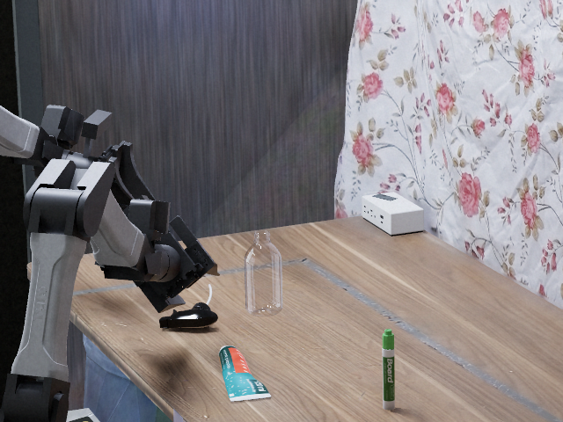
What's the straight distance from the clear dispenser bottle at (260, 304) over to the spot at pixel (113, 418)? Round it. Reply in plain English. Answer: About 1.5 m apart.
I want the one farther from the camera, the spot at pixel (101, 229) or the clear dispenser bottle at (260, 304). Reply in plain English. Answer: My answer is the clear dispenser bottle at (260, 304).
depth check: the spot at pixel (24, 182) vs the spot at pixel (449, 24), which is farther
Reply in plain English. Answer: It would be the spot at pixel (24, 182).
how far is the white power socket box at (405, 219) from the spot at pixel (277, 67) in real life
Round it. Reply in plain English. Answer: Around 1.4 m.
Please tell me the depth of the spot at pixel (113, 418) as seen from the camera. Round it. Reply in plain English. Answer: Approximately 5.0 m.
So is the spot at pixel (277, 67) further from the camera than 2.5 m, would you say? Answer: Yes
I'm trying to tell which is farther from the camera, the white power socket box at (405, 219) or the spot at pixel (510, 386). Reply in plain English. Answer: The white power socket box at (405, 219), by depth.
